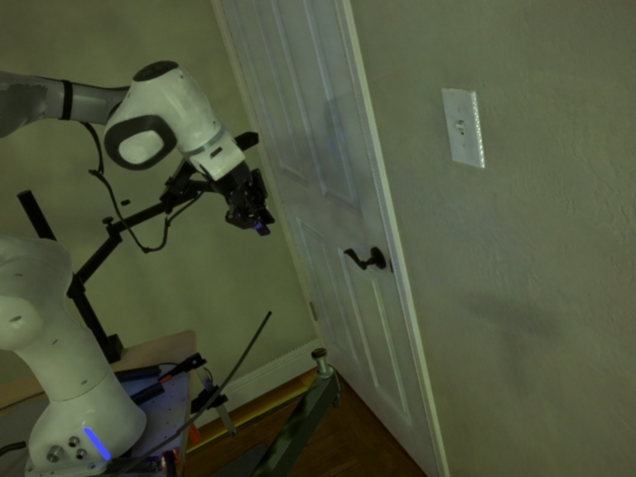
The straight-line distance between pixel (246, 373) and the switch plate near (461, 112) is 1.8 metres.
The straight-line distance between pixel (2, 219) and pixel (254, 230) is 0.9 metres.
The straight-line distance between pixel (339, 112) and pixel (7, 365) is 1.5 metres.
The straight-line distance between pixel (287, 81) and pixel (86, 120) is 0.7 metres.
